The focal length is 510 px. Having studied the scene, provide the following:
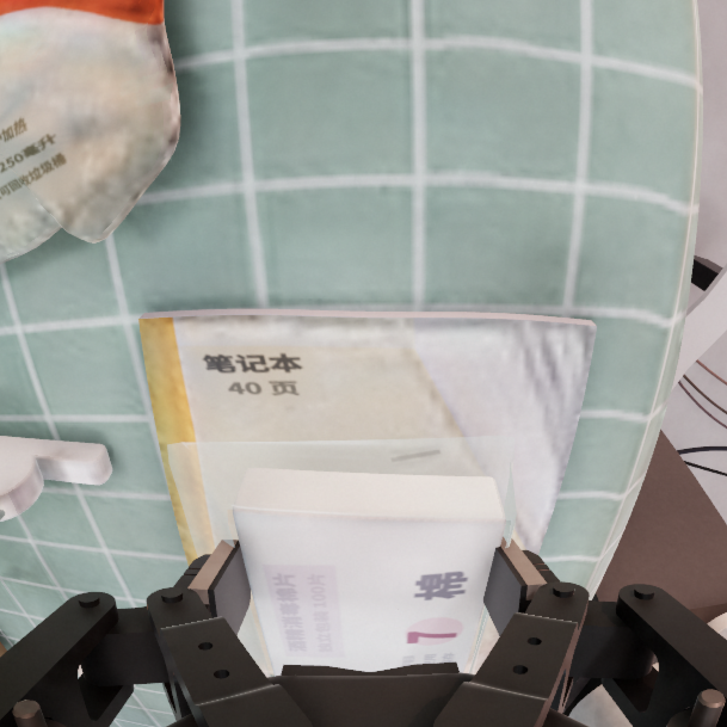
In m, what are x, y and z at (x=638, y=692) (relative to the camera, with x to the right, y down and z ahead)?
(0.060, 0.069, 0.082)

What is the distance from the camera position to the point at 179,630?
0.250 feet

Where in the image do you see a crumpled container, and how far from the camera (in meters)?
(75, 139), 0.107 meters

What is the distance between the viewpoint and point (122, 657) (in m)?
0.088

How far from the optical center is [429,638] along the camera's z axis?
0.150 meters

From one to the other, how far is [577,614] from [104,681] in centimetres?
10.3

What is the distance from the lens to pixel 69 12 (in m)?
0.089

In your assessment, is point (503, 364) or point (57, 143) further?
point (503, 364)

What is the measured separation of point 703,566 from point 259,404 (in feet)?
1.043

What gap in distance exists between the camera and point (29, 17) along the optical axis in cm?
8.9

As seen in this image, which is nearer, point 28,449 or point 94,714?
point 94,714

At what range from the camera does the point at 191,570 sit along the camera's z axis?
124 mm

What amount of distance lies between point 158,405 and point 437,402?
0.093 meters

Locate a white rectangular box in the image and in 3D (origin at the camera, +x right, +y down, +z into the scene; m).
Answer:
(343, 584), at (-0.006, 0.064, 0.139)

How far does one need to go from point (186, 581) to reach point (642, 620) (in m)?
0.108

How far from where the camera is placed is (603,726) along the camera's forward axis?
0.228 m

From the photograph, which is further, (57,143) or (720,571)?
(720,571)

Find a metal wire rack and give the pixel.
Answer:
(16, 460)

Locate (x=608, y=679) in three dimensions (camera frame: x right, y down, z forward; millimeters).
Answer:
(57, 71, 91)

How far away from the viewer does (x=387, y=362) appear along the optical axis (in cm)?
15.4
